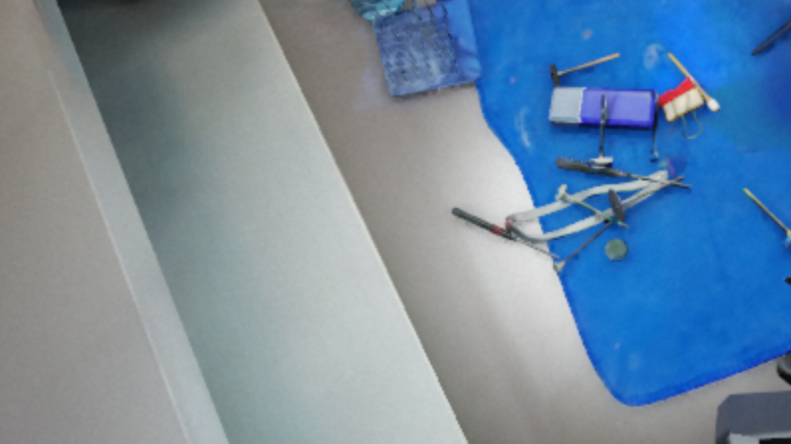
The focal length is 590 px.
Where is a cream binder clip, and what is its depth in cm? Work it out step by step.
Position in the image: (677, 104)
Endpoints: (668, 122), (703, 99)
Apparent size = sqrt((703 - 668)**2 + (122 - 99)**2) = 42 px
Actual size ~ 2.3 cm
Depth = focal length * actual size / apparent size = 590 * 2.3 / 42 = 32.3 cm
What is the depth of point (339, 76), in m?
0.418
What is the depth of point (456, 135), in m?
0.392
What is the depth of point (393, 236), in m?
0.398
